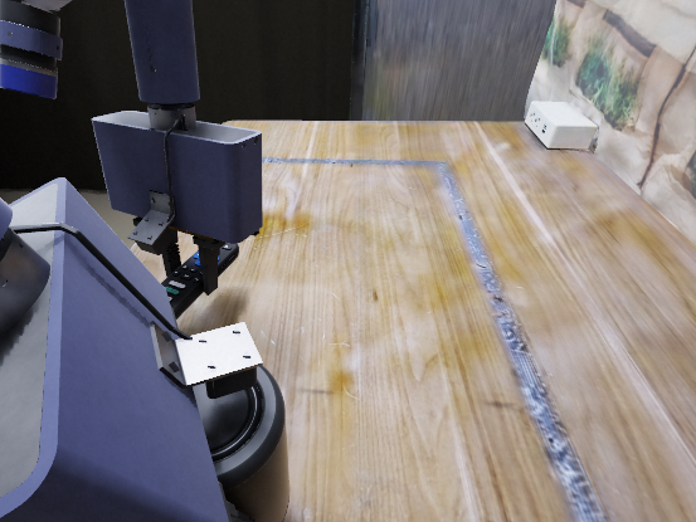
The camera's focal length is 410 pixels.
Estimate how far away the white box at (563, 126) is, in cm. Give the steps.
Real size ≈ 13.5 cm
Endpoints: (526, 126), (597, 126)
Apparent size = 597 - 526 = 71 px
Depth = focal length · real size / apparent size = 410 · 13.5 / 71 = 78.0 cm
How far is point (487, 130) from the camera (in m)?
0.85
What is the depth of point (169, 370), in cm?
16.2
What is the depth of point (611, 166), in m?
0.70
